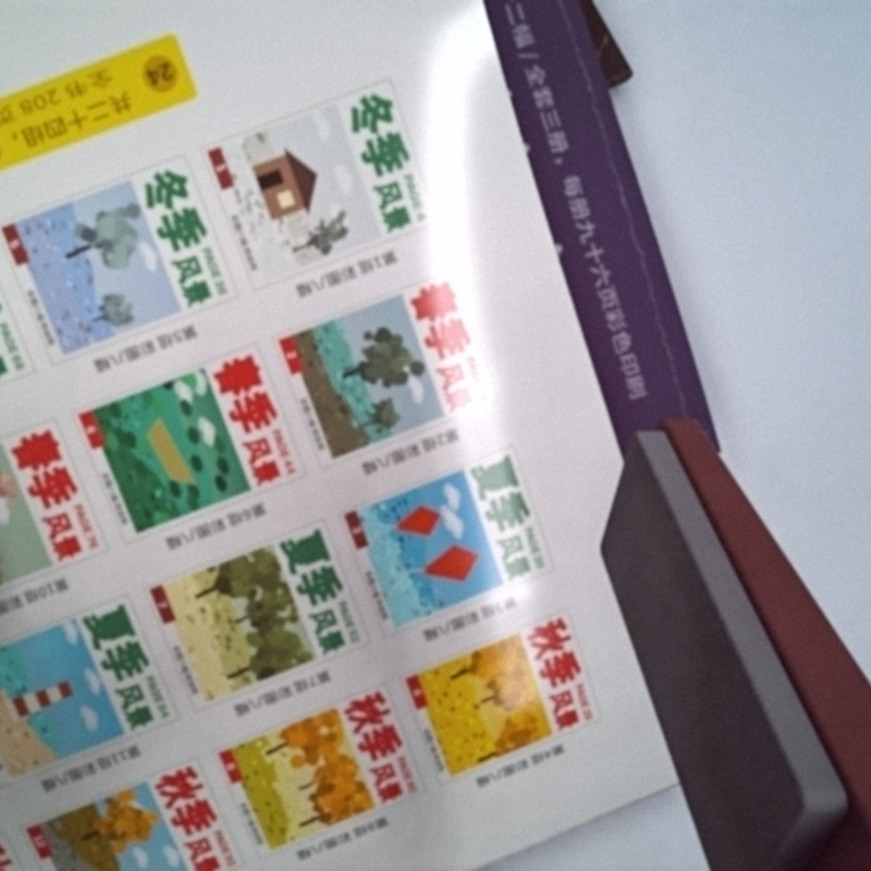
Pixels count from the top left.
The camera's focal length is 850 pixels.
Question: Along the gripper's pointing direction, how far is the fingertip plane from the spot at pixel (471, 100)?
A. 0.012 meters
B. 0.022 meters
C. 0.075 meters
D. 0.041 meters
Answer: C

Question: Relative to the hand, does the spot at pixel (471, 100) fall on the left or right?
A. right
B. left
Answer: A

